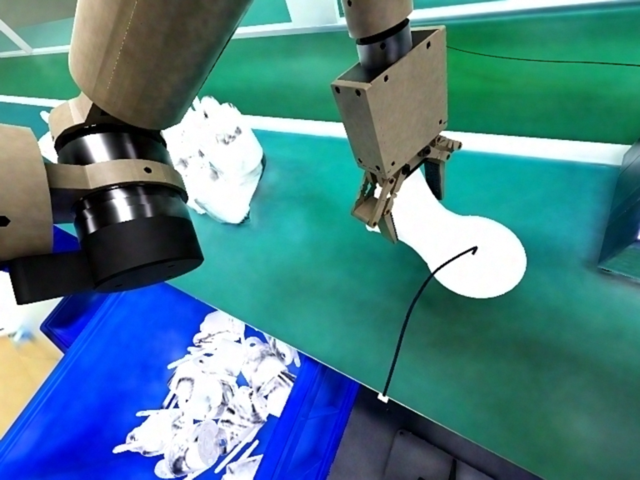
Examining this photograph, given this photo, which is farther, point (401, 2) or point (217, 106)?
point (217, 106)

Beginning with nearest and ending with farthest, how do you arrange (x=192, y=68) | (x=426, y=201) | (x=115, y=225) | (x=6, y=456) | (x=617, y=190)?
1. (x=192, y=68)
2. (x=115, y=225)
3. (x=426, y=201)
4. (x=617, y=190)
5. (x=6, y=456)

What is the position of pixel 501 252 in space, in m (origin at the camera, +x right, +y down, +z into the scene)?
(0.187, 0.012, 0.276)

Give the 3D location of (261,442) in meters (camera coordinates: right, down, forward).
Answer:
(-0.150, 0.520, 0.686)

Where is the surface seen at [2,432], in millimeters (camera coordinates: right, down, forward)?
(-666, 404, 561)

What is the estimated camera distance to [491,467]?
58.7cm

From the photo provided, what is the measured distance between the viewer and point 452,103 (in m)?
0.549

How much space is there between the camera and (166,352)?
734mm

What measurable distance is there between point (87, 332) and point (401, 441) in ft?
2.441

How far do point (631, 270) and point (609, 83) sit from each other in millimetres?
393

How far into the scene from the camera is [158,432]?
2.398ft

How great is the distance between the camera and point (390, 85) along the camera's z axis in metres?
0.188

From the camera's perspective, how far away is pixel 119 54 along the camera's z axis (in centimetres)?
14.3

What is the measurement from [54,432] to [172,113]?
741 mm

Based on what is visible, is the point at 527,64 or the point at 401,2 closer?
the point at 401,2

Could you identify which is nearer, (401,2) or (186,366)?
(401,2)

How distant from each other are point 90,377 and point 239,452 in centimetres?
39.6

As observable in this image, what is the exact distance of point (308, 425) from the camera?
21.21 inches

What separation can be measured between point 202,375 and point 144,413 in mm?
147

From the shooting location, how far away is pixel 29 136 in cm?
15.7

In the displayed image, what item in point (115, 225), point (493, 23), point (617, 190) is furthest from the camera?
point (493, 23)

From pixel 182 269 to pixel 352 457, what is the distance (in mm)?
695

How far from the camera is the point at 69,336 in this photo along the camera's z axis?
42.54 inches
